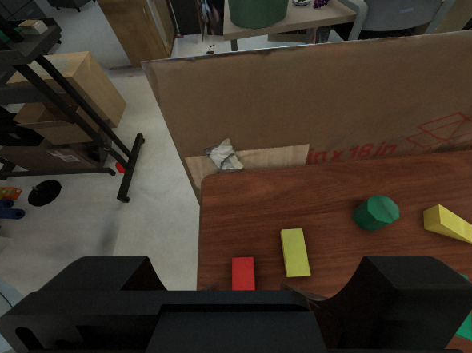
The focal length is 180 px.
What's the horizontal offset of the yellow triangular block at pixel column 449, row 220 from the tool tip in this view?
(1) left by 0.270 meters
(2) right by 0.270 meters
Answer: 2
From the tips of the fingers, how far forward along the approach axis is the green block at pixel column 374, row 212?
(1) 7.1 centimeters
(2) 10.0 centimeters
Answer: 2
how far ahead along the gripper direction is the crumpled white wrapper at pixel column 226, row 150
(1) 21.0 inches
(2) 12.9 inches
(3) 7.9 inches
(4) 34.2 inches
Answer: 3
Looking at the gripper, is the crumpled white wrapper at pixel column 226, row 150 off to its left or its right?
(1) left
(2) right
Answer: 1
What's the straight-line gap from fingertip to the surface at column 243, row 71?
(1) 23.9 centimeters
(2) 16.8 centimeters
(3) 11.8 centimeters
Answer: 1
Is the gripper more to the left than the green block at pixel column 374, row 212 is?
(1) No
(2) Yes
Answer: 2
